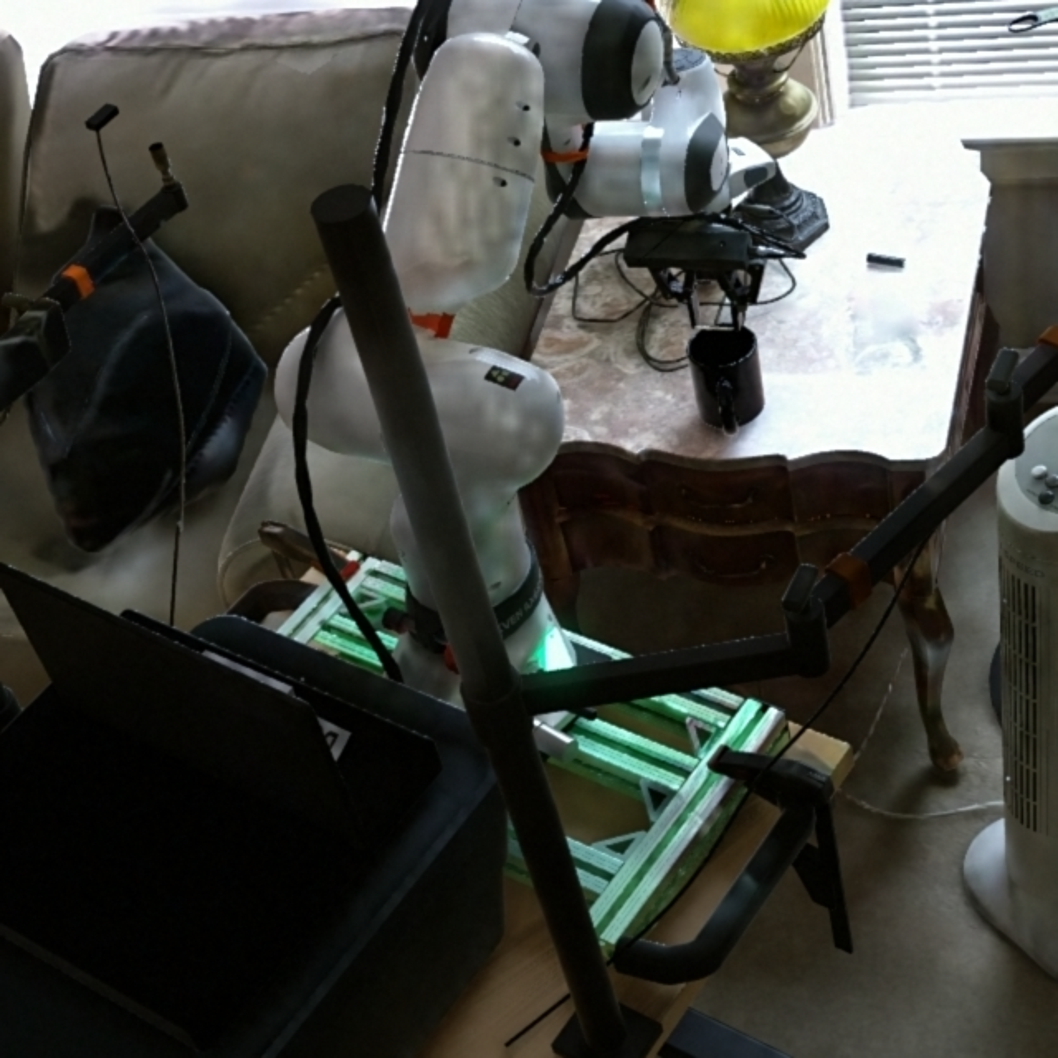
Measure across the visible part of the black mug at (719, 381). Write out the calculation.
Physical size ≈ 8.1 cm
Opposite edges: (692, 385), (762, 376)
Size in the image = √((762 − 692)² + (385 − 376)²) = 71 px
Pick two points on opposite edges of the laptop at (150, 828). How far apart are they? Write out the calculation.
Physical size ≈ 26.9 cm
Opposite edges: (83, 983), (228, 651)
Size in the image = √((228 − 83)² + (983 − 651)²) = 362 px
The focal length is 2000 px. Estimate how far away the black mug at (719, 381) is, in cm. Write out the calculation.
Depth = focal length × physical size ÷ size in the image = 2000 × 8.1 ÷ 71 = 228.2 cm
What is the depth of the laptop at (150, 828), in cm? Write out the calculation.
Depth = focal length × physical size ÷ size in the image = 2000 × 26.9 ÷ 362 = 148.6 cm
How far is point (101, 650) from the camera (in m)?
1.537
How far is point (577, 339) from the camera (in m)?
2.535
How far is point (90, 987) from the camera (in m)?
1.513
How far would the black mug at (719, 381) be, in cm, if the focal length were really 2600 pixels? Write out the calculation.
Depth = focal length × physical size ÷ size in the image = 2600 × 8.1 ÷ 71 = 296.6 cm
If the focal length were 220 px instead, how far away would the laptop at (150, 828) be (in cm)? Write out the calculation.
Depth = focal length × physical size ÷ size in the image = 220 × 26.9 ÷ 362 = 16.3 cm
